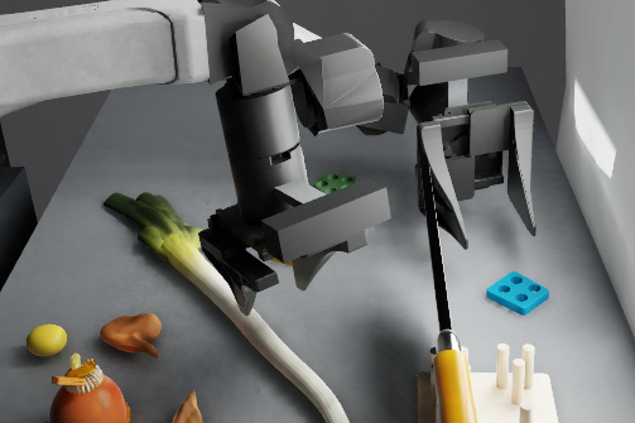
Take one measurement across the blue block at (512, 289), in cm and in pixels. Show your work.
Physical span ≈ 4.6 cm
Edges: (496, 281), (540, 304)
Apparent span = √((540 - 496)² + (304 - 281)²) = 50 px
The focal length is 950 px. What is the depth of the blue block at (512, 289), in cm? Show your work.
Depth = focal length · physical span / apparent span = 950 · 4.6 / 50 = 87.4 cm
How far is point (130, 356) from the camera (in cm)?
84.2
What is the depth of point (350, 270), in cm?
94.0
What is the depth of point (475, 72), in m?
0.934
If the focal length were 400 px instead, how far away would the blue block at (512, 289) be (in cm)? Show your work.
Depth = focal length · physical span / apparent span = 400 · 4.6 / 50 = 36.8 cm
